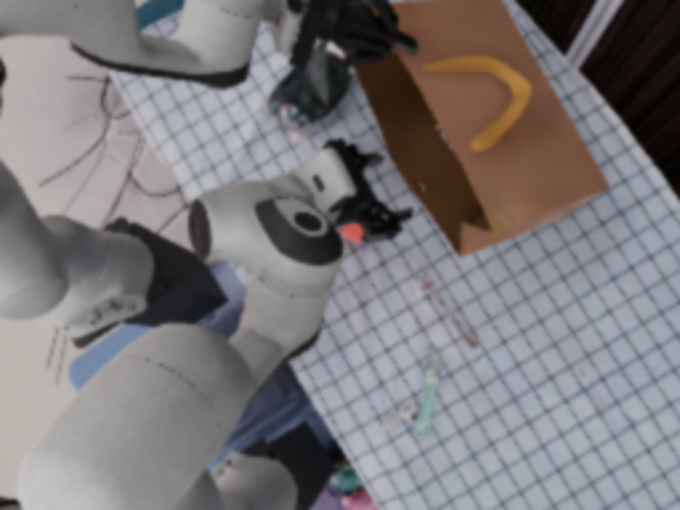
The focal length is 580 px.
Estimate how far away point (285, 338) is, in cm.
66.4
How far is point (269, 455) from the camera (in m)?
1.044
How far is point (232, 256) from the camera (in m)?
0.629
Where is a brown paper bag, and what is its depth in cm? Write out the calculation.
Location: (503, 197)
Endpoints: (401, 2), (533, 229)
Apparent span = √((533 - 401)² + (229 - 2)²) = 263 px
Real span ≈ 42.0 cm
Depth = focal length × real span / apparent span = 580 × 42.0 / 263 = 92.6 cm
